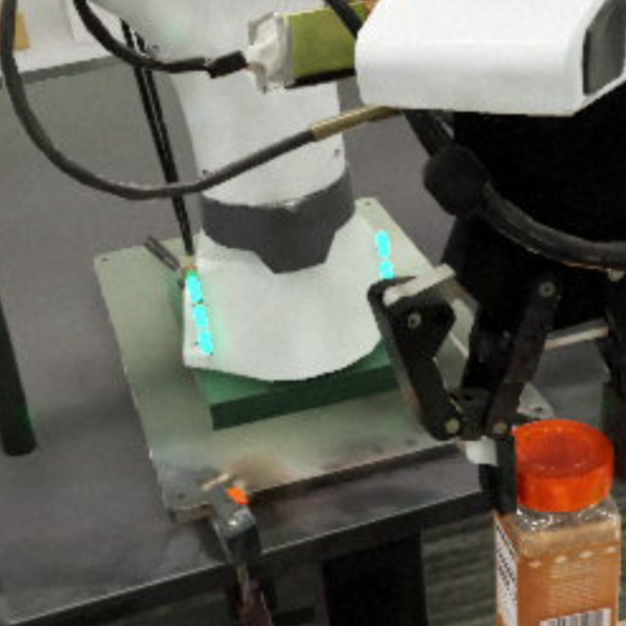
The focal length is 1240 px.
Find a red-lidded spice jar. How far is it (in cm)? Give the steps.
Location: (548, 591)
Edge pixels: (494, 587), (617, 587)
Apparent size = 617 - 494 = 123 px
Actual size: about 5.4 cm
Distance = focal length * actual size / apparent size = 1240 * 5.4 / 123 = 54.4 cm
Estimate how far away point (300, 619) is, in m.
2.254
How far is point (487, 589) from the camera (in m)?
2.290
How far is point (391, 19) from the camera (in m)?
0.342
